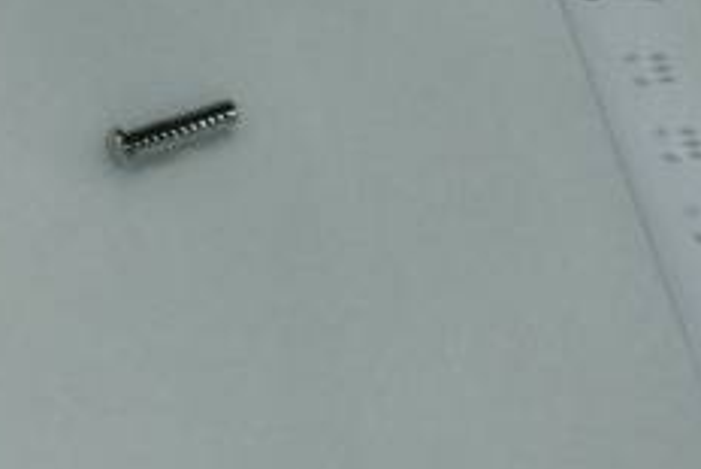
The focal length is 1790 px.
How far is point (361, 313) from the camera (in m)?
0.739
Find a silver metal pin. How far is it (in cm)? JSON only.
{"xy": [149, 134], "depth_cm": 75.4}
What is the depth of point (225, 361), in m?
0.713
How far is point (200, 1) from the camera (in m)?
0.820
